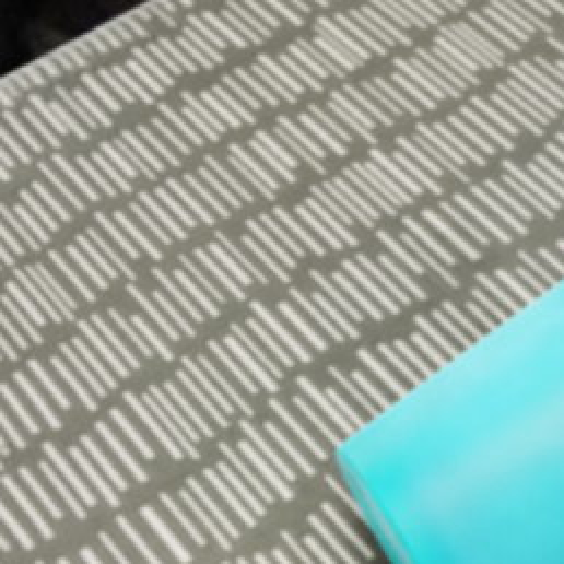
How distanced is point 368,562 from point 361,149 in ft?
0.546

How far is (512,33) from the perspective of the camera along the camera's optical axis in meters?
0.606

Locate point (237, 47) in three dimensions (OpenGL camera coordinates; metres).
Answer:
(-0.017, 0.088, -0.616)

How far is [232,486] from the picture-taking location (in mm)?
486

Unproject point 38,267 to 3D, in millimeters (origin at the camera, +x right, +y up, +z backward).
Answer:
(-81, 5, -552)

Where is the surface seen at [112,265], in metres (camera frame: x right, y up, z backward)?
(-0.056, 0.005, -0.549)

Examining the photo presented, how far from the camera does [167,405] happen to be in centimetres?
50.9

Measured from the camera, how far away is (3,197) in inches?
22.65

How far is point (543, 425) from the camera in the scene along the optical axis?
1.326 ft

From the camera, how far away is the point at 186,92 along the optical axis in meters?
0.602

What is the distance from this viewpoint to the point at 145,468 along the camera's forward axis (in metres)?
0.494

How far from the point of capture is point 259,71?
0.606m

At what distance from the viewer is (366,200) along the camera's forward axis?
0.558 m
